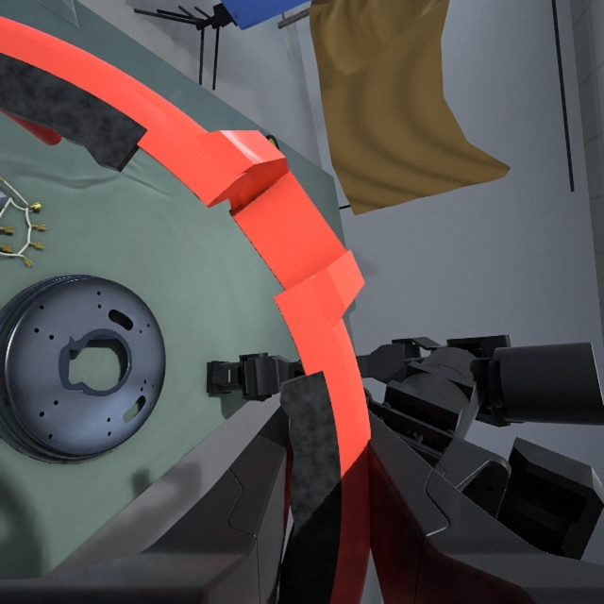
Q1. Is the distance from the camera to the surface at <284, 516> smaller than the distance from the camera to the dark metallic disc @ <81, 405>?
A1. Yep.

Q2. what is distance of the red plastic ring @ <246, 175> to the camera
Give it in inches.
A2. 3.2

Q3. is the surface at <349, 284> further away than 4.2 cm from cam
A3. Yep.

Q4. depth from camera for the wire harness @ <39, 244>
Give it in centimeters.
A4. 42.4

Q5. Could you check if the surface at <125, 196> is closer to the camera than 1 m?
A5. Yep.

